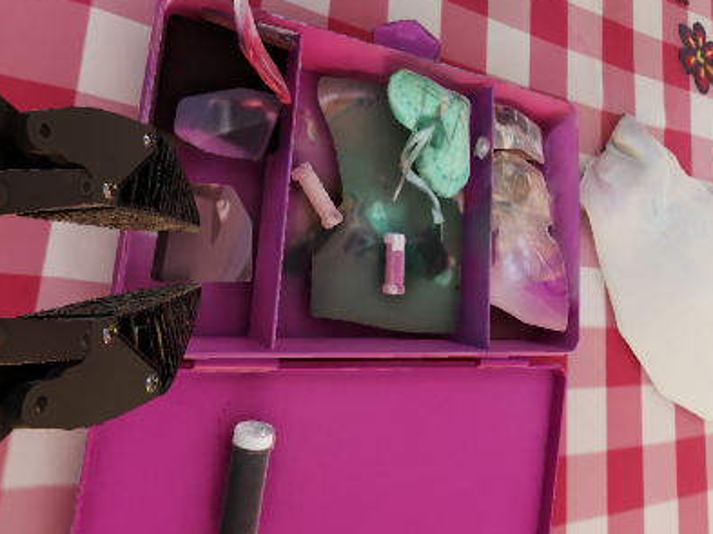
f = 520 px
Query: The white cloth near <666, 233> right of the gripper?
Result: yep
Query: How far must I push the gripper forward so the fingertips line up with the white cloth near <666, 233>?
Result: about 27.5 cm
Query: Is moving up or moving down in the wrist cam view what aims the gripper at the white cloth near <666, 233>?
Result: up
